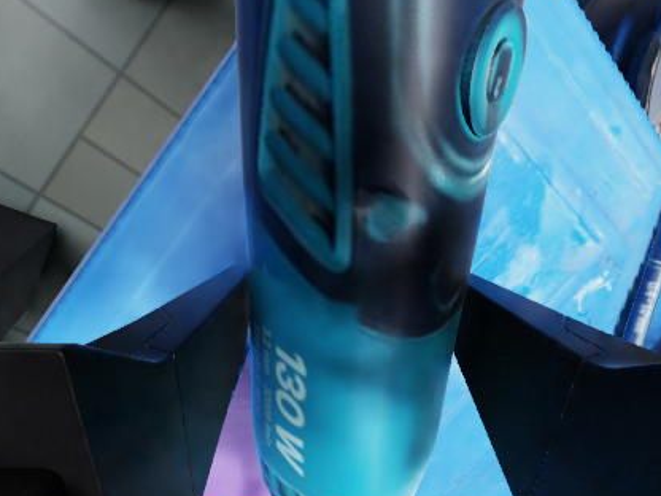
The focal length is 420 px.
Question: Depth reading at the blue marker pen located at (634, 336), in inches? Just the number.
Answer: 9.5

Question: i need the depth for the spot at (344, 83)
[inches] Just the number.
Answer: 2.4

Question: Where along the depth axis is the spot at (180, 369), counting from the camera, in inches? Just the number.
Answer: 2.4

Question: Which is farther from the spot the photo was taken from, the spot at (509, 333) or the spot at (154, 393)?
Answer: spot at (509, 333)

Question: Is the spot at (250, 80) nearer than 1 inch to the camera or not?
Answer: No.

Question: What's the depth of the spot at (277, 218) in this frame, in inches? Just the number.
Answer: 3.1

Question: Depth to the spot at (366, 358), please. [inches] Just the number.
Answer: 3.1

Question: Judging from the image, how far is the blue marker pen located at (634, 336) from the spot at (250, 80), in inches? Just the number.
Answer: 10.4

